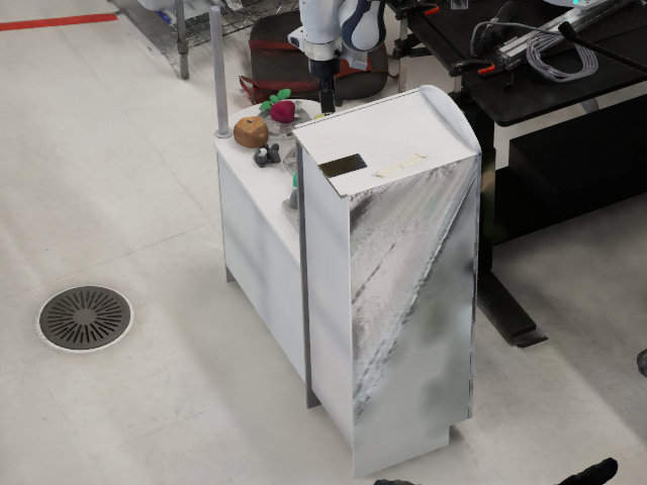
Let me know the depth of the small grey toy animal located at column 273, row 156. Answer in m. Round it. Reply in plain English.
=> The depth is 4.4 m.
The plush beet located at column 278, row 108 is how far from the brown plush located at column 244, row 129 (m)? Round it. Reply in plain English.
=> Around 0.1 m.
I'd like the distance from the camera to the brown plush located at column 244, row 129. Answer in m. Round it. Reply in plain English.
=> The depth is 4.4 m.
Give the depth of the plush beet located at column 278, row 108 relative to the camera. Answer in m. Round it. Reply in plain English.
=> That's 4.5 m.
what depth is the spot at pixel column 311, row 191 at
Answer in m. Round it. Reply in plain English.
=> It's about 3.9 m away.
Let me check the distance from the spot at pixel column 311, row 191 to the small grey toy animal located at column 273, row 156. Answer in m. Round it. Reply in plain English.
=> ~0.5 m
Need to know if the spot at pixel column 478, row 95 is further from the camera than the spot at pixel column 573, row 199. Return a boolean.
=> False
